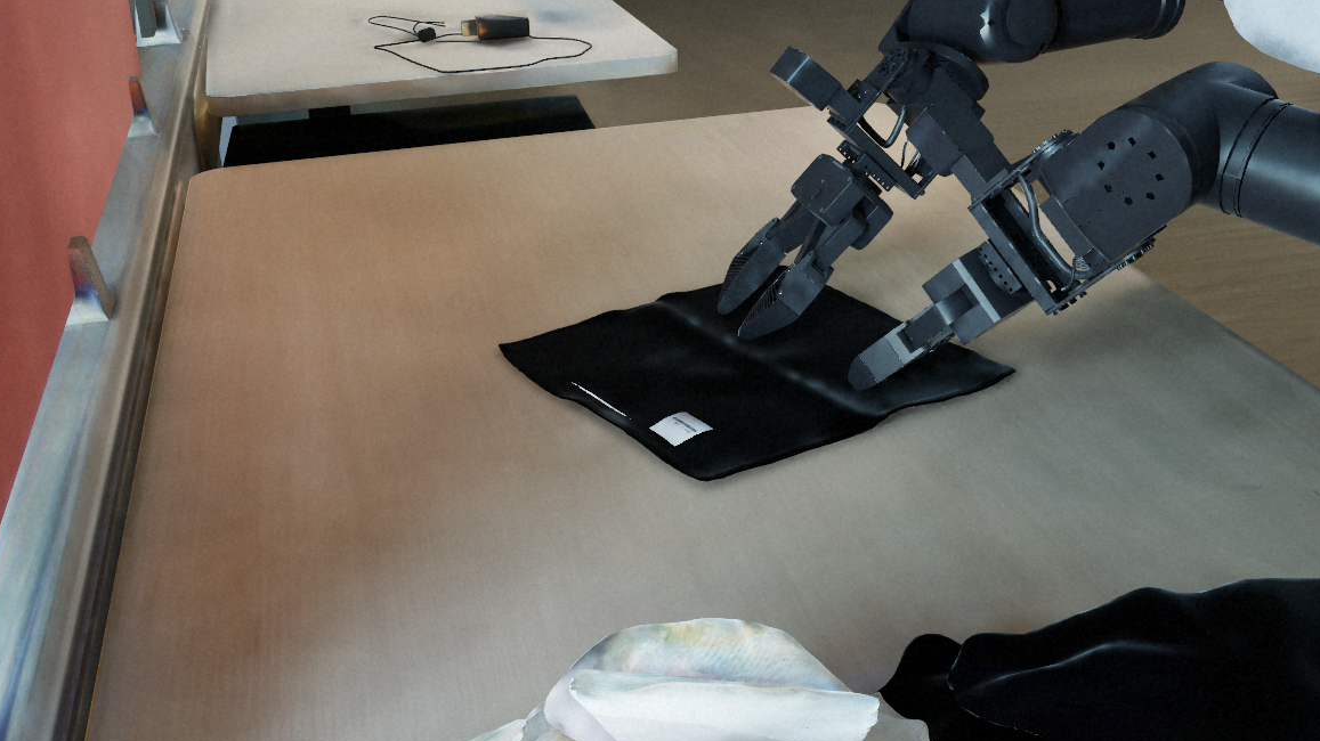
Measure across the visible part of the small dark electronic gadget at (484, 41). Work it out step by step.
Physical size ≈ 31.8 cm
Opposite edges: (374, 46), (570, 38)
Size in pixels = √((570 − 374)² + (46 − 38)²) = 196 px
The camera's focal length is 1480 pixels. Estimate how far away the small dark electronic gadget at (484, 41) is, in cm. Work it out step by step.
Depth = focal length × physical size / size in pixels = 1480 × 31.8 / 196 = 240.1 cm
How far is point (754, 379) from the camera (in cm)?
122.0
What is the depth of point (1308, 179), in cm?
86.8
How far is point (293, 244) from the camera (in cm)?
159.4
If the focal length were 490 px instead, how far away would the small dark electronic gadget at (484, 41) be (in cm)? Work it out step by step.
Depth = focal length × physical size / size in pixels = 490 × 31.8 / 196 = 79.5 cm
